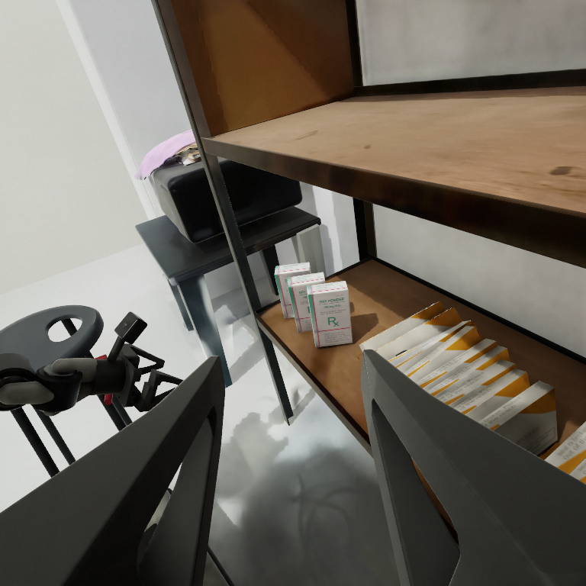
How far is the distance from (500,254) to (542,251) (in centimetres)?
47.3

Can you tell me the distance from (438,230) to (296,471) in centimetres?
62.2

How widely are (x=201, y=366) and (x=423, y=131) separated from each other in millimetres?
355

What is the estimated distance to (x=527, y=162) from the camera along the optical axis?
238 millimetres

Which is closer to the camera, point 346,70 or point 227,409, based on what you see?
point 346,70

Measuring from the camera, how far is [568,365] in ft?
1.768

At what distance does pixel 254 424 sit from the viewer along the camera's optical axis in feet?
3.303

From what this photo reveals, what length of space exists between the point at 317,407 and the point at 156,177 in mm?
754

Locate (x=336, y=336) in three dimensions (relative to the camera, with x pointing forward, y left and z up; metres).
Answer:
(0.655, -0.078, -0.076)

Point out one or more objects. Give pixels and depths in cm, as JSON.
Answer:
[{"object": "purple cloth", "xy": [172, 143], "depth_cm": 101.3}, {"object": "box", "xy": [451, 397], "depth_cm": 43.5}]

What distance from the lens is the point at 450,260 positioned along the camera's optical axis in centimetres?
70.1

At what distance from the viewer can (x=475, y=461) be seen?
0.184 ft

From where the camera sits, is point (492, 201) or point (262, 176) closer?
point (492, 201)

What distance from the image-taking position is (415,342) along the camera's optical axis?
1.790 feet

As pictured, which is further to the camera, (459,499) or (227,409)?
(227,409)

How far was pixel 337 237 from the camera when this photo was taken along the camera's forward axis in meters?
1.046

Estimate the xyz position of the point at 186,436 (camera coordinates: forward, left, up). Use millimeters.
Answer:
(77, 22, -30)

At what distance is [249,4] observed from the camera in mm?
586
